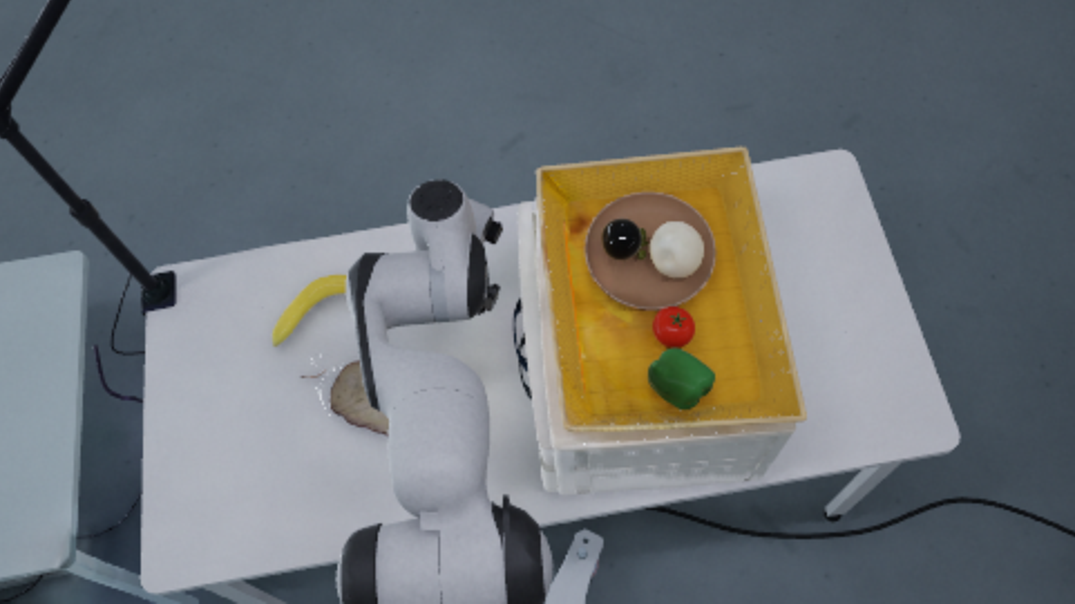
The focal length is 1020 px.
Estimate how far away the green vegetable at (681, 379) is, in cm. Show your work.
Actual span ≈ 8.0 cm
Endpoints: (655, 360), (702, 395)
Span in pixels = √((702 − 655)² + (395 − 360)²) = 59 px
Distance from the camera = focal length × actual span / span in pixels = 1020 × 8.0 / 59 = 138.3 cm
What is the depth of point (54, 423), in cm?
182.9
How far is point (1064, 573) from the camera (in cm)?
231.3
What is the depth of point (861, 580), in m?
2.330
